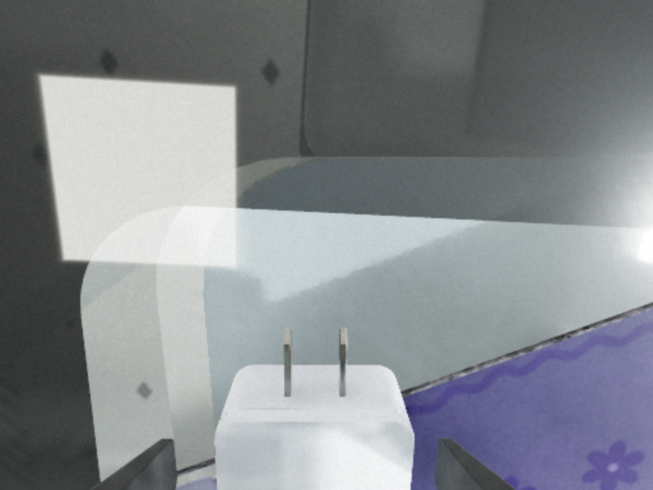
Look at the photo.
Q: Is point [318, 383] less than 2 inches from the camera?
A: no
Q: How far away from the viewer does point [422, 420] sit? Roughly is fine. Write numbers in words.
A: four inches
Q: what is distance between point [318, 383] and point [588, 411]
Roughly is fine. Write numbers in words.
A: three inches
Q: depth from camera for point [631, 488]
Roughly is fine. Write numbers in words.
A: five inches
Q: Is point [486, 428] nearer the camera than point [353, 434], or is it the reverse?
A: point [353, 434]
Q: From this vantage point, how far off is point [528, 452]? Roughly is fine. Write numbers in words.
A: five inches
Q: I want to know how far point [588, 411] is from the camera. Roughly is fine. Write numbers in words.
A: four inches
